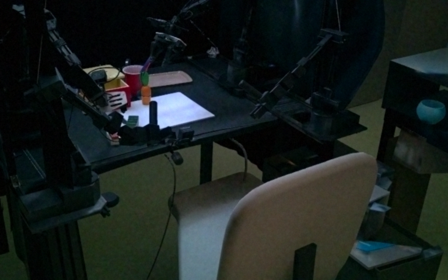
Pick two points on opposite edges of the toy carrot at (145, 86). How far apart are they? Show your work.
Actual size ≈ 9.7 cm
Edges: (144, 71), (146, 96)
Size in the image = √((146 − 144)² + (96 − 71)²) = 25 px
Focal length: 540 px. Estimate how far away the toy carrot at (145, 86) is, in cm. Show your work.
Distance from the camera = focal length × actual size / size in the image = 540 × 9.7 / 25 = 209.5 cm
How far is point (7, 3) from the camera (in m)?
2.109
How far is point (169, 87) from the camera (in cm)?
236.9
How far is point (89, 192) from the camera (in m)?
1.470
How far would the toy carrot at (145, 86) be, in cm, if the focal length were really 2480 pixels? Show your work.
Distance from the camera = focal length × actual size / size in the image = 2480 × 9.7 / 25 = 962.2 cm
